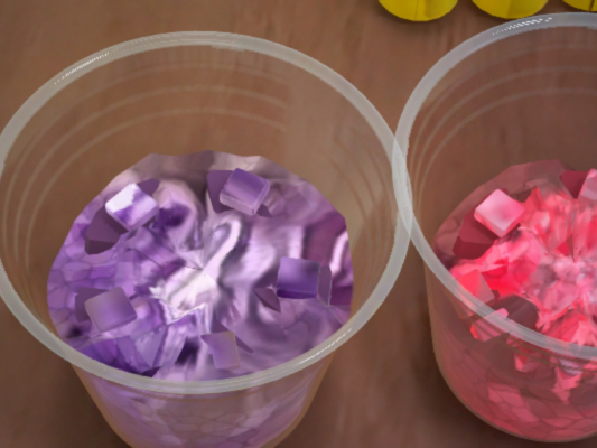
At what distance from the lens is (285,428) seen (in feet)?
1.248

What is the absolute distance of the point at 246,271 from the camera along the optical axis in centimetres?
36.7

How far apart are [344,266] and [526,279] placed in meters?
0.050

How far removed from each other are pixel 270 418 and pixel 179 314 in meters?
0.034

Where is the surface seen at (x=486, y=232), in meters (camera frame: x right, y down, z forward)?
(0.050, 0.002, 0.391)

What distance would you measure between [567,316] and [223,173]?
9.5cm

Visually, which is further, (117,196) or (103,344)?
(117,196)

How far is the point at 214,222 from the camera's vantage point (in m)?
0.374

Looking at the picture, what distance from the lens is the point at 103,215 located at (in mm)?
377

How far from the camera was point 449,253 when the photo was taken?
1.297ft

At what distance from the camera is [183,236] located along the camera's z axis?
1.221 ft

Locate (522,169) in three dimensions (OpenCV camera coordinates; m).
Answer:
(0.061, -0.015, 0.400)

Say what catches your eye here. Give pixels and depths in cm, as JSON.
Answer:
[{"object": "pink block", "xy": [503, 213], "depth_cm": 38.7}, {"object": "purple block", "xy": [130, 206], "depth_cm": 37.1}]

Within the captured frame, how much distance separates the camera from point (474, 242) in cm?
38.9

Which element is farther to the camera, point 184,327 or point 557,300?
point 557,300

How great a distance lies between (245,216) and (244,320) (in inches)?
1.09

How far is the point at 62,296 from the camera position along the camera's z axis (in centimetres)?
36.7
